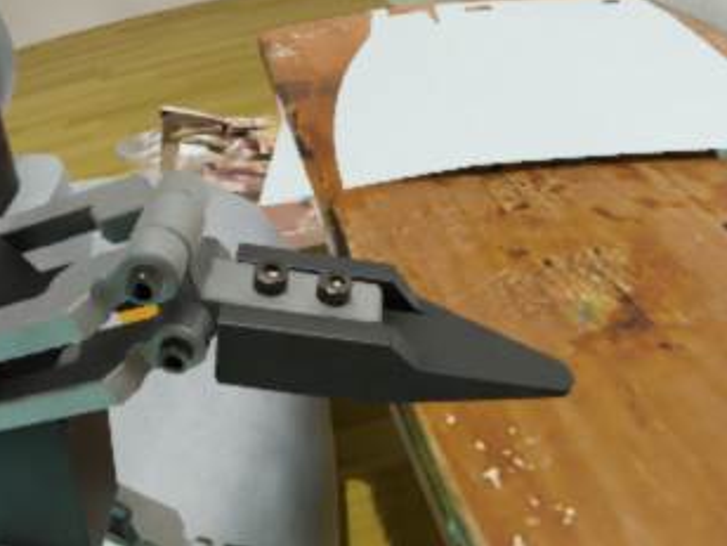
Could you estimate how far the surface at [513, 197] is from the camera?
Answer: It's about 42.0 cm away.
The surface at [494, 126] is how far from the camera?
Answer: Estimated at 48.8 cm.
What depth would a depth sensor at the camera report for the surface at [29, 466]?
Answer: I'd say 13.4 cm.
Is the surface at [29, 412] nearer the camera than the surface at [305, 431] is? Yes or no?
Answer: Yes.
